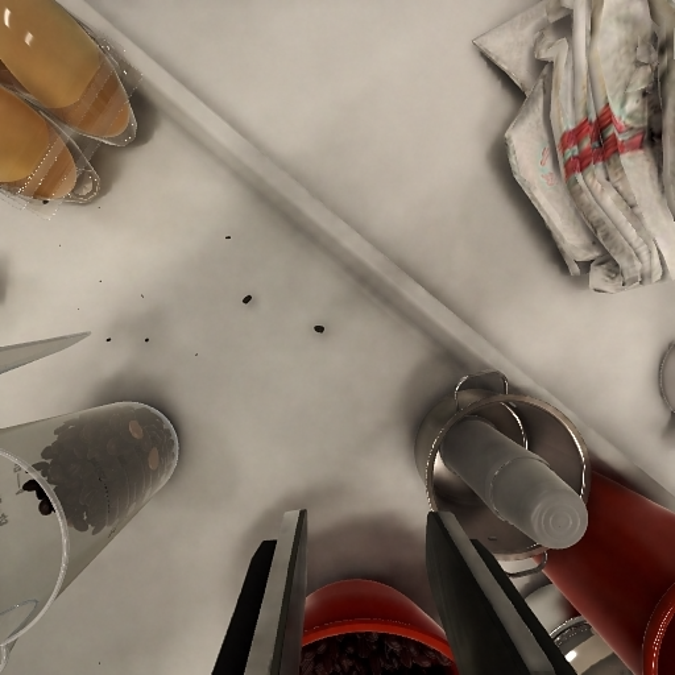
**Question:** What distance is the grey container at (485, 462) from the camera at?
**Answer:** 13.1 centimeters

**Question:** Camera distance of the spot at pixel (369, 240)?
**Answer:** 18.0 centimeters

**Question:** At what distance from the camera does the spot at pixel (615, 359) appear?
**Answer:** 18.5 centimeters

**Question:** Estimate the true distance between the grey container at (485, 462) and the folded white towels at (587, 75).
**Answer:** 21.5 centimeters

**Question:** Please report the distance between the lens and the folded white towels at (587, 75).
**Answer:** 12.7 centimeters

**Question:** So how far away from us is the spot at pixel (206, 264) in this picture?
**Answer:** 17.3 centimeters

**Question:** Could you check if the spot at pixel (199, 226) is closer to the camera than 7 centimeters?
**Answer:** No

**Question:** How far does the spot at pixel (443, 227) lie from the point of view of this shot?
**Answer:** 18.1 centimeters

